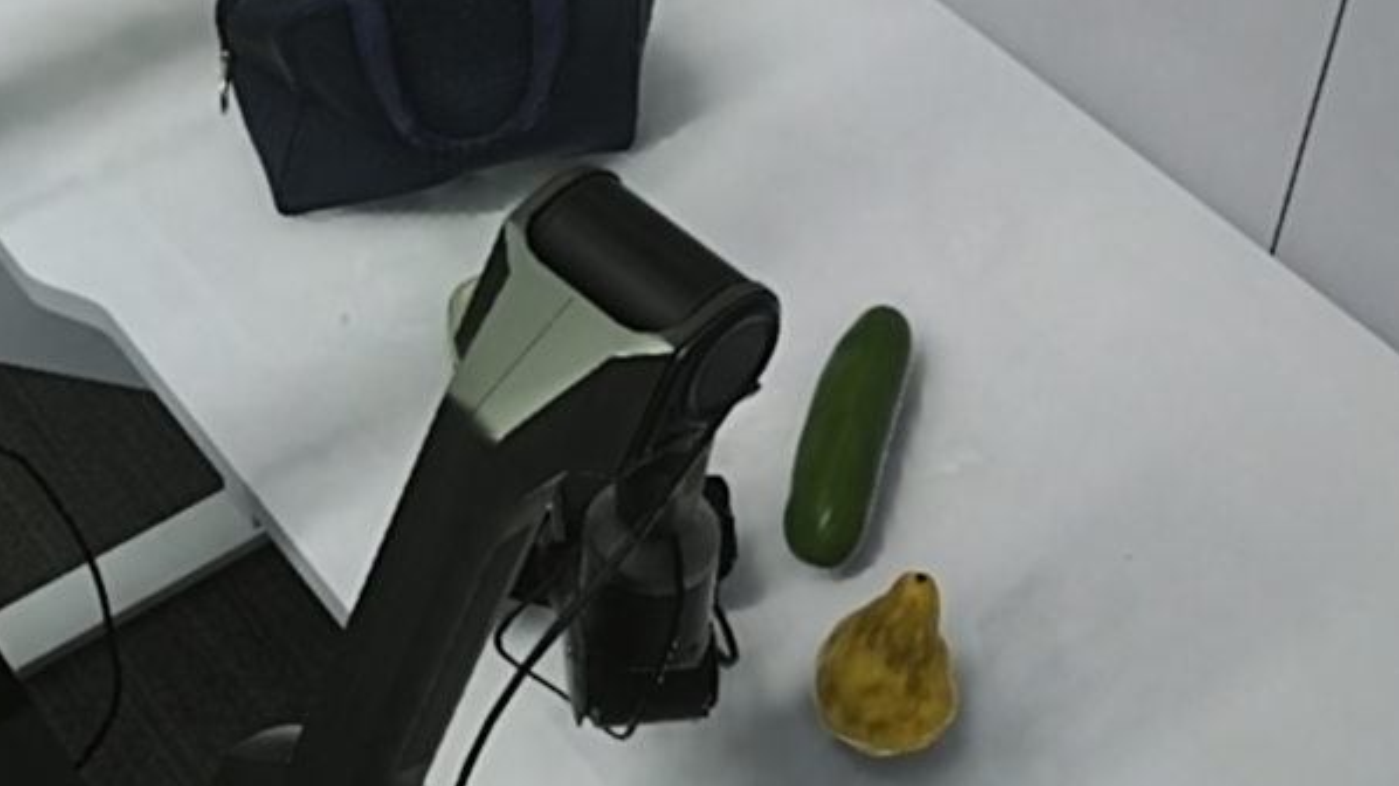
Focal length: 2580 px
Operator: How far is it from the green cucumber near 822,497 over to the yellow pear near 869,674?
Robot: About 0.12 m
Operator: would the yellow pear be more than 0.03 m across
Write 1 for yes and 0 for no.
Robot: 1
Operator: farther from camera: the yellow pear or the dark blue lunch bag?
Robot: The dark blue lunch bag
Operator: How far into the scene is the green cucumber, counting from the camera?
Robot: About 1.32 m
Operator: Would you mind estimating how wide the green cucumber is?
Robot: About 0.05 m
